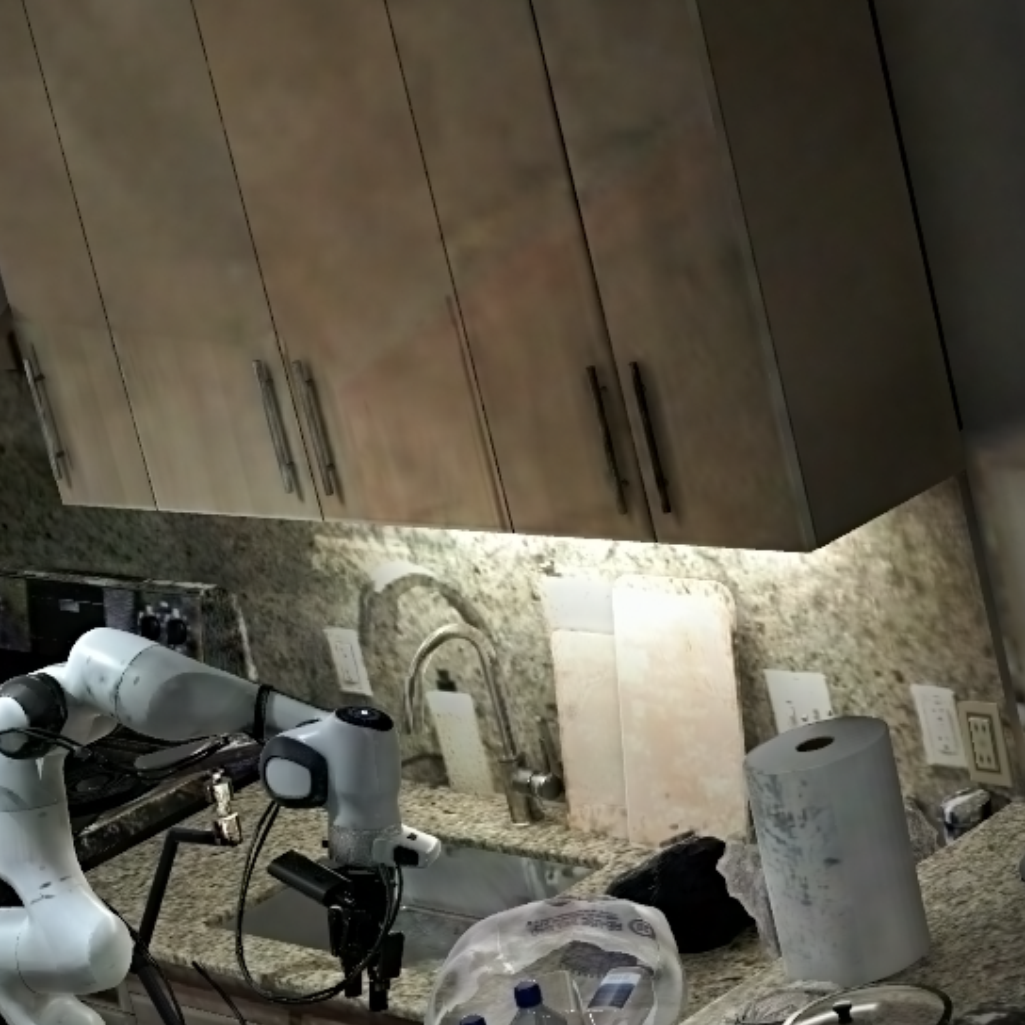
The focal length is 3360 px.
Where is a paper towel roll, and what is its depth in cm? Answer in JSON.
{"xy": [869, 926], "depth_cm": 402.9}
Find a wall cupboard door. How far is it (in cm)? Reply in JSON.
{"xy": [649, 249], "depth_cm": 421.7}
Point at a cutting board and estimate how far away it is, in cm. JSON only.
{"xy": [667, 701], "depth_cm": 486.2}
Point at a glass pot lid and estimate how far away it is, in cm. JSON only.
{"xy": [920, 1016], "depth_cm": 376.6}
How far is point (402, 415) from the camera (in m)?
4.69
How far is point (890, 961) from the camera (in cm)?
404.6
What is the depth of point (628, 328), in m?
4.29
